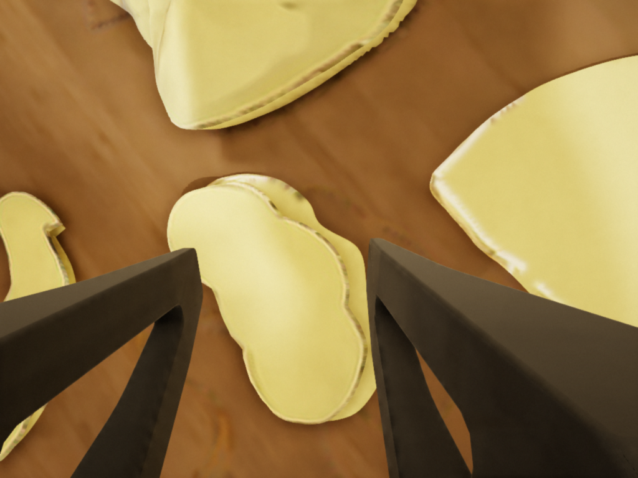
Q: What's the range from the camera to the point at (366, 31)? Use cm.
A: 16.2
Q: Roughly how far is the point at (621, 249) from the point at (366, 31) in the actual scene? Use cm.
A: 12.6
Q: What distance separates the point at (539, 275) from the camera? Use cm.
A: 15.7
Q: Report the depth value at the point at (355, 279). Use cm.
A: 16.2
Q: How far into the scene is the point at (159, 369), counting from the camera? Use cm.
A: 8.1
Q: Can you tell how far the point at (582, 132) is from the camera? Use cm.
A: 16.0
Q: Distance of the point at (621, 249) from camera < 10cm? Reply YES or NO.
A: NO
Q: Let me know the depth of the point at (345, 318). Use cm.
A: 15.9
